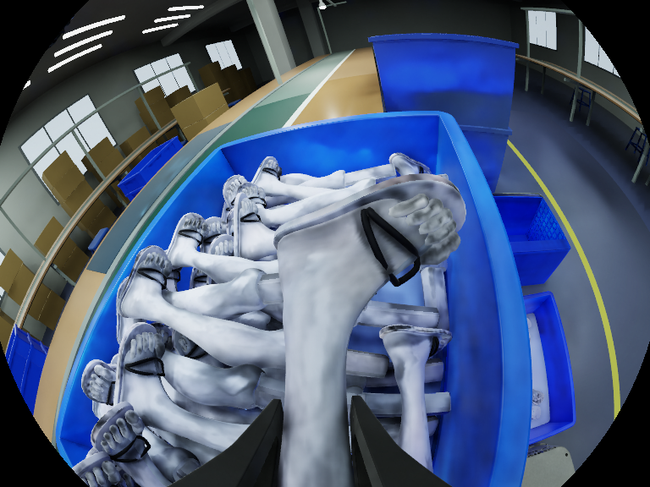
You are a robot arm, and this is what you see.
Along the viewing direction, how far away is the toy leg at [330, 297]?
(1) 33 mm
(2) 53 mm
(3) 20 mm
(4) 85 mm
(4) 85 mm
Estimate depth: the sandal sole at [412, 188].
(1) 47 mm
(2) 14 mm
(3) 84 mm
(4) 26 mm
(3) 84 mm
Distance of the point at [164, 429] from camera < 72 mm?
(1) No
(2) Yes
(1) No
Which sits closer to the camera, the point at [455, 458] or the point at [324, 311], in this frame?
(1) the point at [324, 311]
(2) the point at [455, 458]
(1) the point at [324, 311]
